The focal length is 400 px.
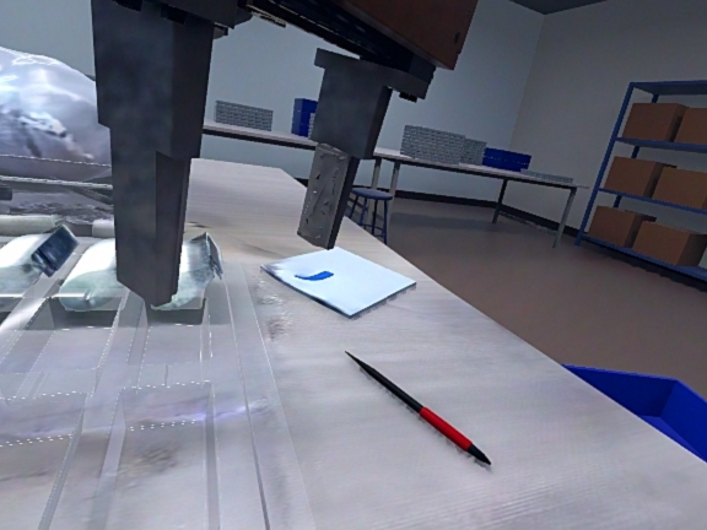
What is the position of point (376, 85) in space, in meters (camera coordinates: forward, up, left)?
(0.141, 0.063, -0.008)

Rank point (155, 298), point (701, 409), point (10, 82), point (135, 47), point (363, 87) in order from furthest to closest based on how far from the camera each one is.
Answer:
point (701, 409) → point (10, 82) → point (363, 87) → point (155, 298) → point (135, 47)

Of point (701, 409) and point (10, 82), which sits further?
point (701, 409)

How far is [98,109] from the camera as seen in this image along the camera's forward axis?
0.303 ft

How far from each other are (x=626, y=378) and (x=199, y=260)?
1.445 meters

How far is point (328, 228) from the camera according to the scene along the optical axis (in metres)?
0.163

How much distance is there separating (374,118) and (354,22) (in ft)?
0.121

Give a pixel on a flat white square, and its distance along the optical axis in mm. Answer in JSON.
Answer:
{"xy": [357, 286], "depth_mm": 382}

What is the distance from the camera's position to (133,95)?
8.5 cm

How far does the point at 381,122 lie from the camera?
0.150 meters

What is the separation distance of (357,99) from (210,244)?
0.207 meters

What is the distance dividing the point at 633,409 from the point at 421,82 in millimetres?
1572

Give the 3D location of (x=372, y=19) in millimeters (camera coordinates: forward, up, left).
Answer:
(107, 65, -5)

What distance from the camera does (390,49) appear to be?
134mm

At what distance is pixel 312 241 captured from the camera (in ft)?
0.551

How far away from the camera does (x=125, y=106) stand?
3.42 inches

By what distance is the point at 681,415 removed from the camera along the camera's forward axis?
1.240 m

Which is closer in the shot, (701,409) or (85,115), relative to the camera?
(85,115)
